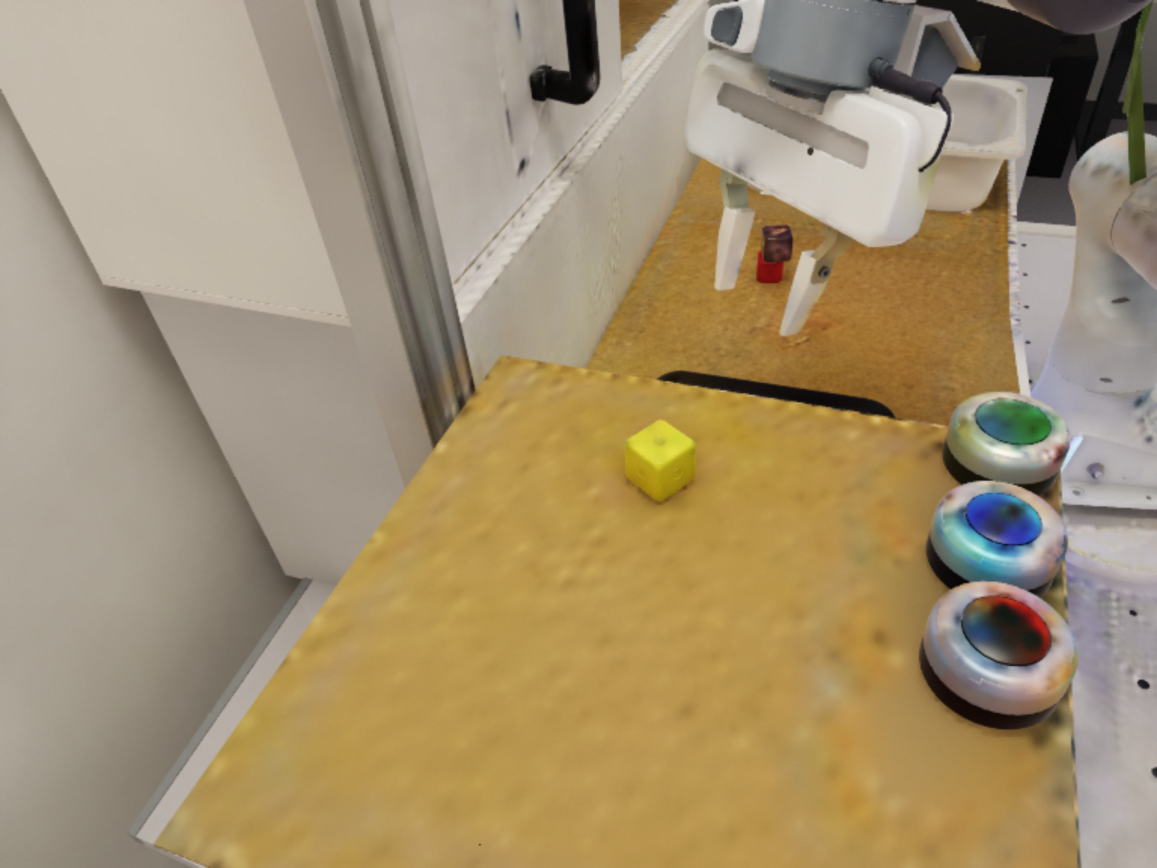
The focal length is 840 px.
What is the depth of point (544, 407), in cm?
65.2
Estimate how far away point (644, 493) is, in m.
0.576
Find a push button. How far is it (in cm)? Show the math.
Pixel: (1032, 699)
Endpoints: (965, 718), (1028, 592)
Size in pixels = √((1028 - 965)² + (718 - 592)²) = 141 px
True size ≈ 7.5 cm
Distance from the camera = focal length · true size / size in pixels = 840 · 7.5 / 141 = 44.7 cm
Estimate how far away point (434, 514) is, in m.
0.580
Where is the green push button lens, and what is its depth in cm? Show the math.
Pixel: (995, 424)
Endpoints: (976, 421), (1048, 421)
Size in pixels = 1048 - 976 = 72 px
True size ≈ 4.3 cm
Distance from the camera = focal length · true size / size in pixels = 840 · 4.3 / 72 = 50.2 cm
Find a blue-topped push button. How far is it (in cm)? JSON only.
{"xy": [955, 538], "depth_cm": 47.9}
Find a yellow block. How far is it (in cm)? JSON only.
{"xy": [659, 467], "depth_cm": 54.6}
